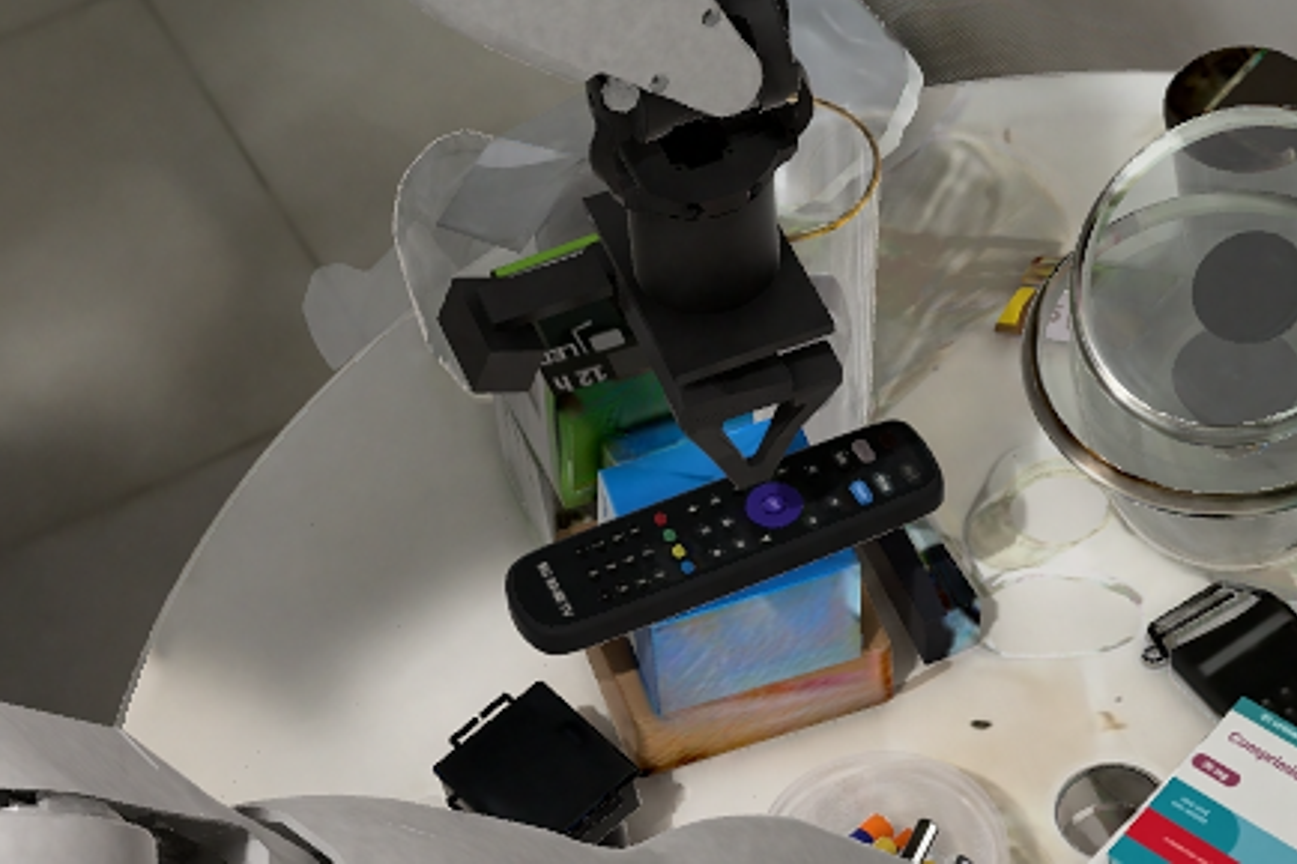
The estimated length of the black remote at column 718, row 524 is 19 cm.
